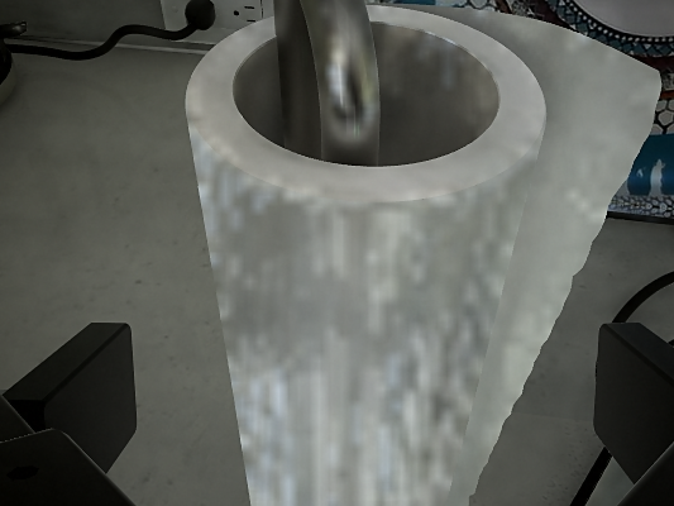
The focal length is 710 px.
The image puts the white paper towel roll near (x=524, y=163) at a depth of 10.1 centimetres.
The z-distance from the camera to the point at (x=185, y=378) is 42.6 centimetres.
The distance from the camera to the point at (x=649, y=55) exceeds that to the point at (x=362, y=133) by 39.5 centimetres.
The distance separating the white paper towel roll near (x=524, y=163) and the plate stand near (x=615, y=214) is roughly 41.0 centimetres.
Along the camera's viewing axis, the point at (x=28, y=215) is 52.8 centimetres out.
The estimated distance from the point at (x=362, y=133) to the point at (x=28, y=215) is 48.7 centimetres.
